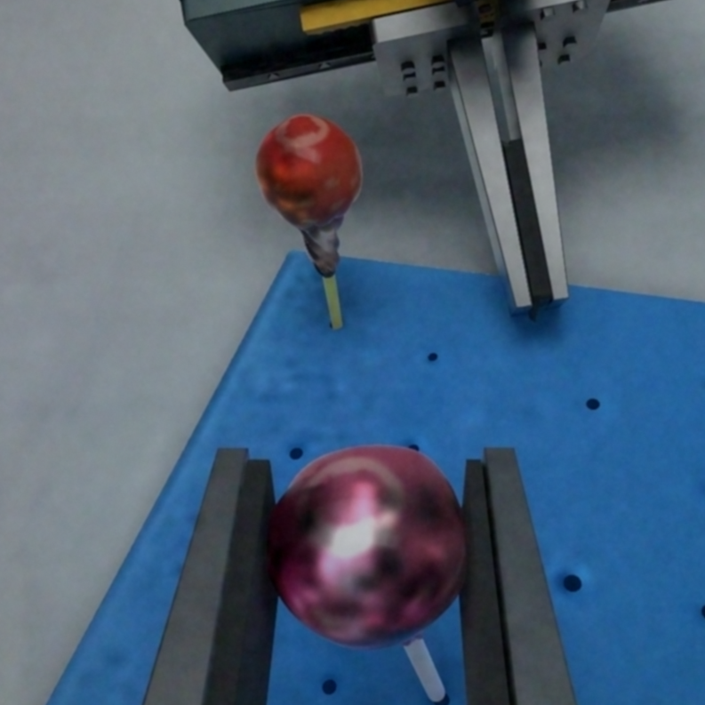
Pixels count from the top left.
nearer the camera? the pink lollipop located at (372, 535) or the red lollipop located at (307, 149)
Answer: I'd say the pink lollipop.
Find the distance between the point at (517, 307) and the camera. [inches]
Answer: The point at (517, 307) sits about 8.1 in away.
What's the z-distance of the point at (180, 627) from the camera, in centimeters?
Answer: About 9.4 cm.
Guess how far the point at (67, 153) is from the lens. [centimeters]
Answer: Approximately 34.2 cm.
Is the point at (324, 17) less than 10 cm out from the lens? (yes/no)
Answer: no
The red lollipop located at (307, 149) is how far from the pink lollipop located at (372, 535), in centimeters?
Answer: I get 11.0 cm.
